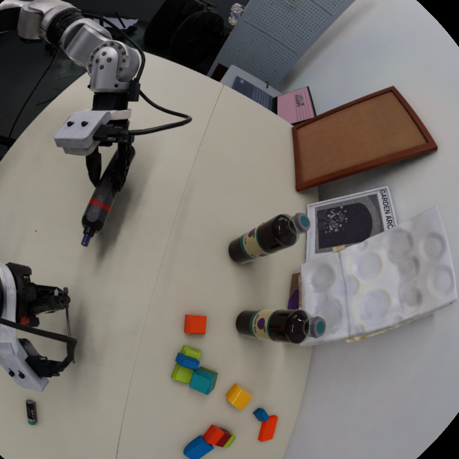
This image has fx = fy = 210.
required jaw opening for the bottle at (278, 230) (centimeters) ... 5.2
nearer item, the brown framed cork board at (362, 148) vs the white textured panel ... white textured panel
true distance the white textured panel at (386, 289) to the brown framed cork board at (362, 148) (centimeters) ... 37.9
